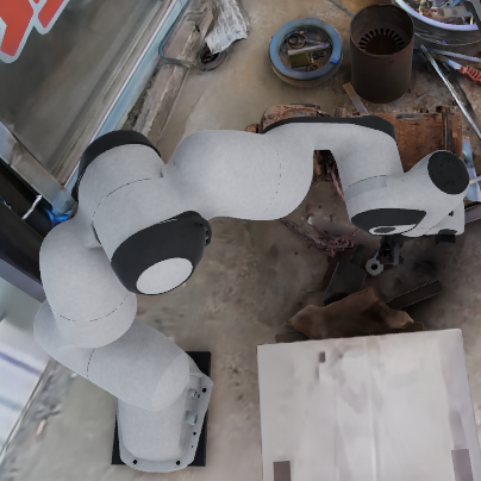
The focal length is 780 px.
Looking at the picture, what's the actual width of the brown motor stator housing? Answer in a sentence.
The brown motor stator housing is roughly 0.12m across.
The brown motor stator housing — real length? Answer in a sentence.
Based on the photo, the length of the brown motor stator housing is estimated at 0.22m.
Quick one: depth of the brown motor stator housing? Answer in a sentence.
The depth of the brown motor stator housing is 1.62m.
